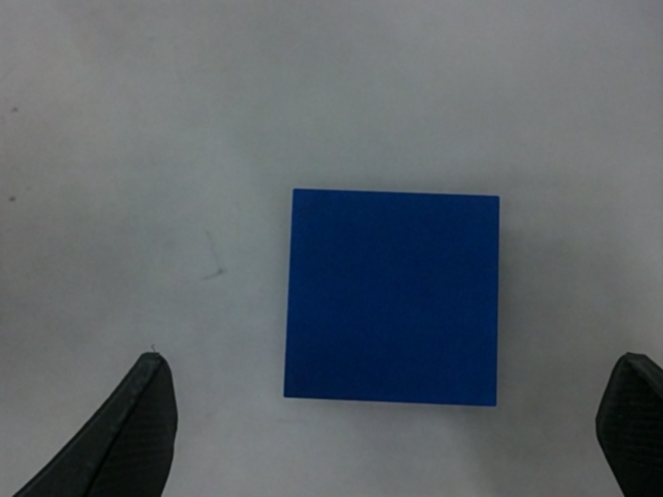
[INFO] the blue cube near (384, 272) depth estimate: 14.5 cm.
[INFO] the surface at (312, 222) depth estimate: 14.7 cm.
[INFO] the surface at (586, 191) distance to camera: 19.6 cm.
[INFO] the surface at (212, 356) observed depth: 19.4 cm.
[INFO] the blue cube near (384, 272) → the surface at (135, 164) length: 10.0 cm.
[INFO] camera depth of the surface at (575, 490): 18.8 cm.
